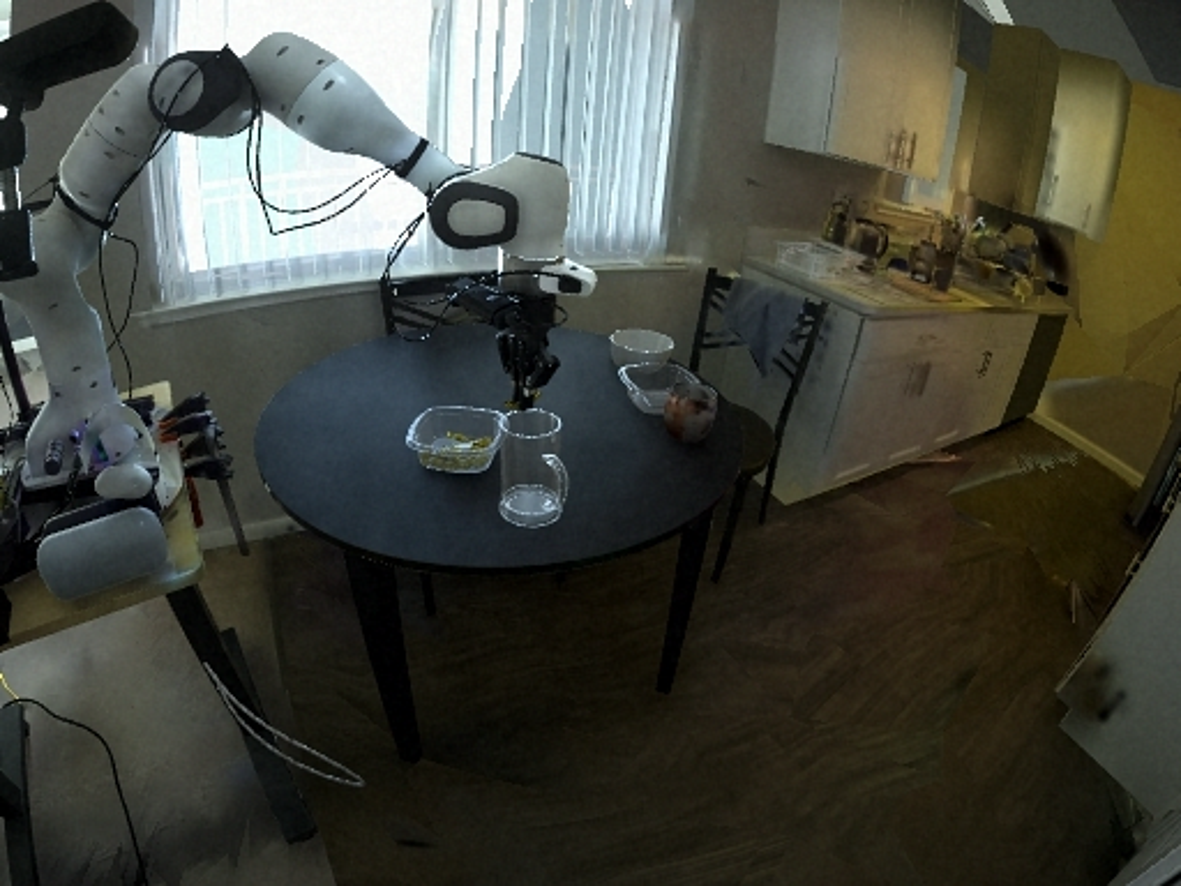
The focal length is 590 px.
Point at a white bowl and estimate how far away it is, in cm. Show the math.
Position in the image: (626, 356)
Edge pixels: (611, 349), (672, 349)
Size in pixels = 672 − 611 = 61 px
Real size ≈ 14.7 cm
Depth = focal length × real size ÷ size in pixels = 590 × 14.7 ÷ 61 = 142.2 cm
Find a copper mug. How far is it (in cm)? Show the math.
Position in the image: (688, 421)
Edge pixels: (664, 413), (714, 413)
Size in pixels = 714 − 664 = 50 px
Real size ≈ 9.8 cm
Depth = focal length × real size ÷ size in pixels = 590 × 9.8 ÷ 50 = 115.6 cm
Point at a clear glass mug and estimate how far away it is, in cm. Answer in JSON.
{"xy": [529, 483], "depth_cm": 86.9}
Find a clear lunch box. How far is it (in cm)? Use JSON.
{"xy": [430, 437], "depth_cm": 109.8}
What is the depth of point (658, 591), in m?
1.84
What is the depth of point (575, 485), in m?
1.02
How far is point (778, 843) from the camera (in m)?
1.11
